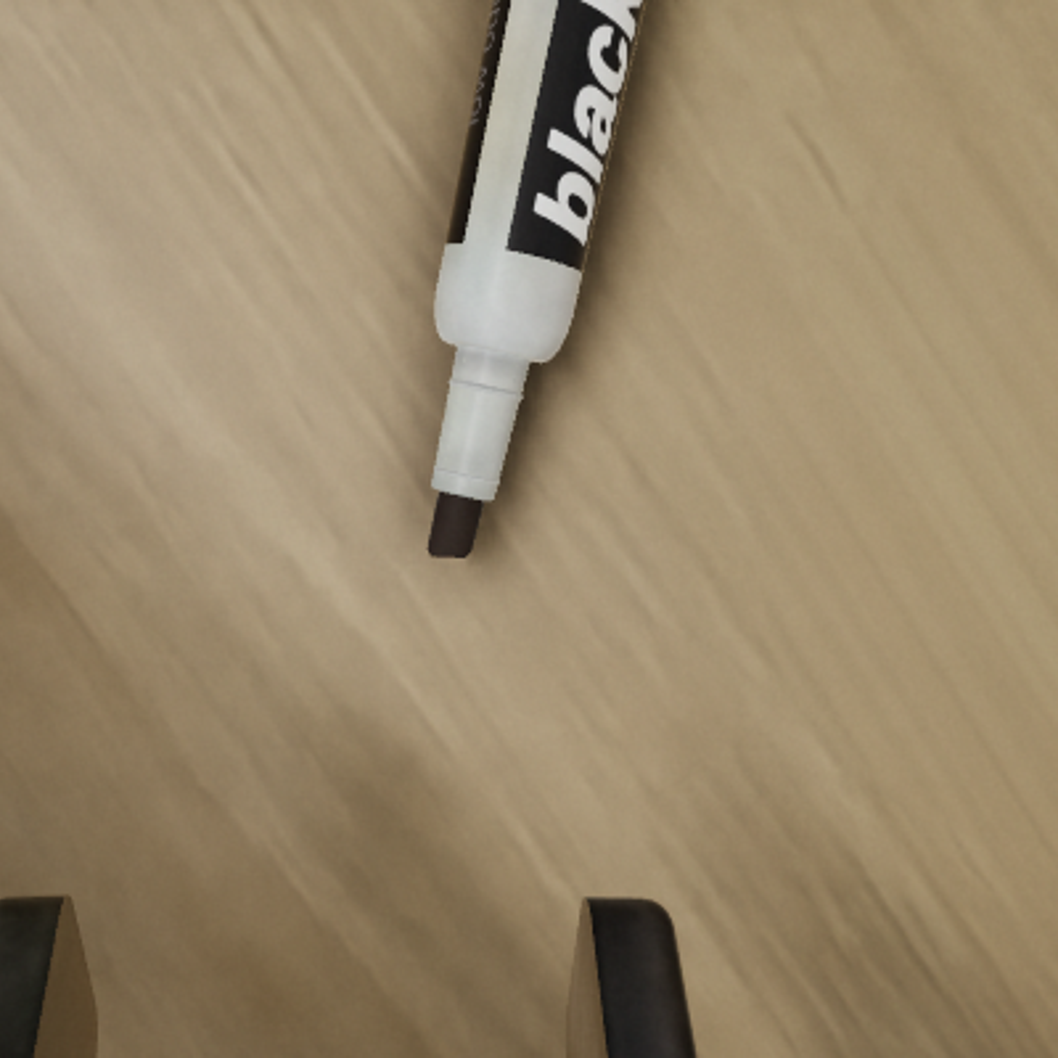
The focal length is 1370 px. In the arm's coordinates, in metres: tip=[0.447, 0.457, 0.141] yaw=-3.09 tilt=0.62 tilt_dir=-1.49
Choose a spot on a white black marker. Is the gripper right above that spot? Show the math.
White black marker: pixel (577, 96)
Spot straight below the gripper: (354, 746)
Error right in the picture ≈ 0.026 m
Error up in the picture ≈ 0.082 m
Picture right, in the arm's axes = (cos(yaw), sin(yaw)) = (cos(-3.09), sin(-3.09)) = (-0.999, -0.052)
Picture up, in the arm's axes = (-sin(yaw), cos(yaw)) = (0.052, -0.999)
Move = error right × picture right + error up × picture up = 0.026 × (-0.999, -0.052) + 0.082 × (0.052, -0.999) = (-0.022, -0.083) m
Goal = tip + move = (0.447, 0.457) + (-0.022, -0.083) = (0.425, 0.374) m
Length of the move = √((-0.022)² + (-0.083)²) = 0.086 m
Lined up (within 0.02 m)? 0.086 ≥ 0.02, so no
